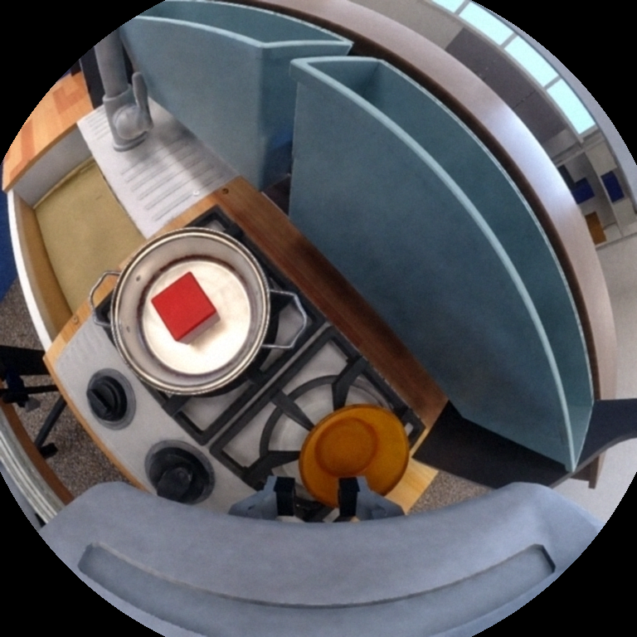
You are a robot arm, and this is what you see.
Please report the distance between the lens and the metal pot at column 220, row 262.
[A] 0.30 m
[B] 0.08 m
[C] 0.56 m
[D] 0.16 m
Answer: [D]
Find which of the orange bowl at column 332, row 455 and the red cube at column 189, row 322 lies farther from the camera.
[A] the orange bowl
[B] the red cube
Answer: [A]
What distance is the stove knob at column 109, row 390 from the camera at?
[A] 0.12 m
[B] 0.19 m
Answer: [A]
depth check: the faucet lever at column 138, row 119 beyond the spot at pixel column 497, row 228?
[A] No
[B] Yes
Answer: [B]
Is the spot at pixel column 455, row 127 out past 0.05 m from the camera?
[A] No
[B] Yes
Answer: [B]
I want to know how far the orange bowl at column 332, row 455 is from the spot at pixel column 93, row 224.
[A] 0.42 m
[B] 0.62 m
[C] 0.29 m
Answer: [A]
